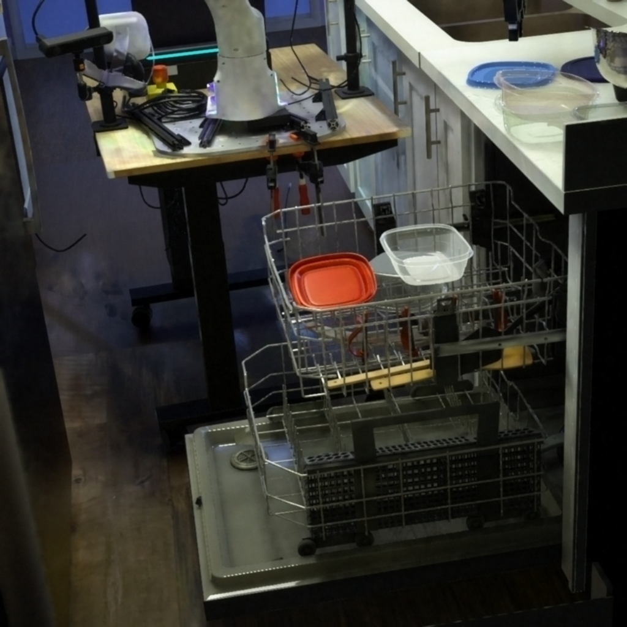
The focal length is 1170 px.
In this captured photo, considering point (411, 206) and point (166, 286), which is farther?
point (166, 286)

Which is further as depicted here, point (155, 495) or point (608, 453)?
point (155, 495)

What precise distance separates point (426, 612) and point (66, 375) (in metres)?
1.459

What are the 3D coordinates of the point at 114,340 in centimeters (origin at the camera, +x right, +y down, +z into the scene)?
(-60.5, 8.1, 356.2)

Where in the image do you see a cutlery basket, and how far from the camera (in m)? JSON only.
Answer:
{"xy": [369, 452], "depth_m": 2.137}

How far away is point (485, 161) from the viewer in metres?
2.514

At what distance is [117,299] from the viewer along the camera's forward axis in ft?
12.567

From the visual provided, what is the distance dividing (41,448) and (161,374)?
109.7cm

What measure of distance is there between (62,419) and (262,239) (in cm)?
160.7

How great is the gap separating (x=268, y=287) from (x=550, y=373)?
4.225 ft

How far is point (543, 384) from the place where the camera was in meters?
2.726

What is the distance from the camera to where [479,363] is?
2.132 metres

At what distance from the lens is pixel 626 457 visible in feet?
7.150

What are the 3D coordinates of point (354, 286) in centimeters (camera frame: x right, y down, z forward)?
(7.9, -5.2, 228.1)

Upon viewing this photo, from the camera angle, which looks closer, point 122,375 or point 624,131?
point 624,131

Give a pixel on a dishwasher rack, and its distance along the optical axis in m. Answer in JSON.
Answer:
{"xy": [286, 414], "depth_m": 2.528}

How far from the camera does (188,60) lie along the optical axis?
3069 mm

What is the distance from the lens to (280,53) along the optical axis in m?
3.408

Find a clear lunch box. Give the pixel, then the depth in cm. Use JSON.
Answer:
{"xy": [452, 263], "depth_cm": 221.3}

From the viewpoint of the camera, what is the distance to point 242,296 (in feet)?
12.393
